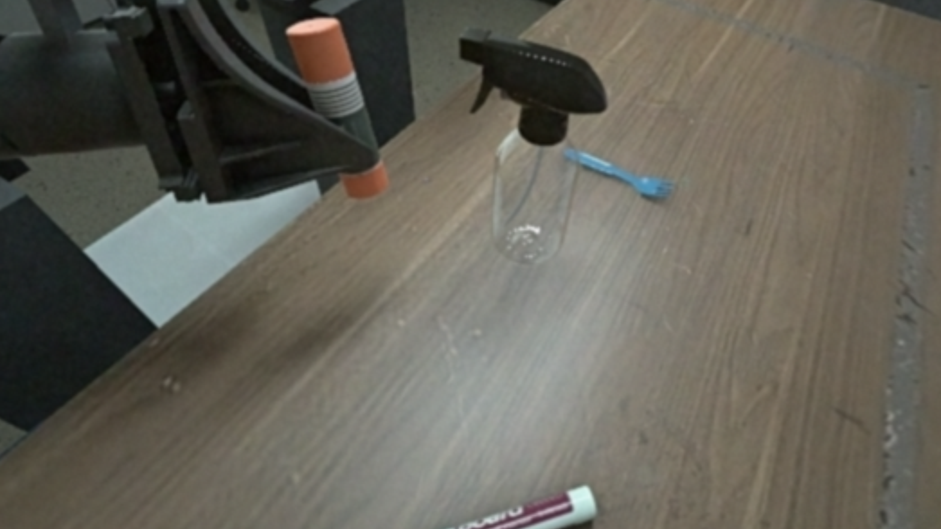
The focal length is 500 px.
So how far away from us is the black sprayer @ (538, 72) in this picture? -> 28.6 centimetres
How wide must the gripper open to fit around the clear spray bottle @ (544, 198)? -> 5.6 centimetres
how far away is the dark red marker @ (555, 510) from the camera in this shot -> 28.3 centimetres
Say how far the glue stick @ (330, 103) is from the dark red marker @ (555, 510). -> 25.7 centimetres
